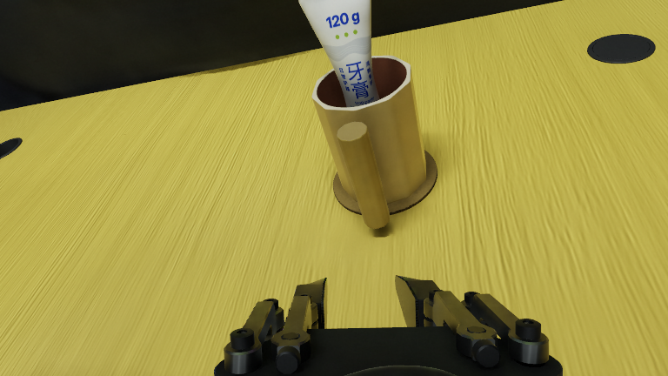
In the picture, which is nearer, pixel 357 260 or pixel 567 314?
pixel 567 314

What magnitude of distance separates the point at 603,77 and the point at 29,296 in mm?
619

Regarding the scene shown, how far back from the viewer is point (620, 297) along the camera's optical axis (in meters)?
0.269

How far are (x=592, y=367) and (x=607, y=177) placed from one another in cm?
16.3

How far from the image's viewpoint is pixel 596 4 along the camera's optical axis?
21.21 inches

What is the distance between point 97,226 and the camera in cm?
47.6

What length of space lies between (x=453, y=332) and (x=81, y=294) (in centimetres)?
39.3

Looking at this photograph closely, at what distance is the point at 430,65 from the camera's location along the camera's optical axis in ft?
1.764

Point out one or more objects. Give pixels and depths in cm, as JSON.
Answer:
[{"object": "tan cup", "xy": [370, 159], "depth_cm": 30.2}, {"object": "round brown coaster", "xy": [430, 168], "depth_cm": 39.6}]

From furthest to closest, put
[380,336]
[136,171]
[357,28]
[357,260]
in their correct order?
[136,171] → [357,260] → [357,28] → [380,336]

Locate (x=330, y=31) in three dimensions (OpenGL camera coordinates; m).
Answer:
(-0.003, 0.116, -0.313)

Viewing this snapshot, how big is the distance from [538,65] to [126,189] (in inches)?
19.90

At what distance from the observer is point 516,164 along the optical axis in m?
0.376

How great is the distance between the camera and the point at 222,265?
1.251 feet

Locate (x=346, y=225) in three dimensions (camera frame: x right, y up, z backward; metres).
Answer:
(0.011, -0.034, -0.376)

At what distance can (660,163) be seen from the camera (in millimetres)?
336

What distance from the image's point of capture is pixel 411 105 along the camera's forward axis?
33.1 cm
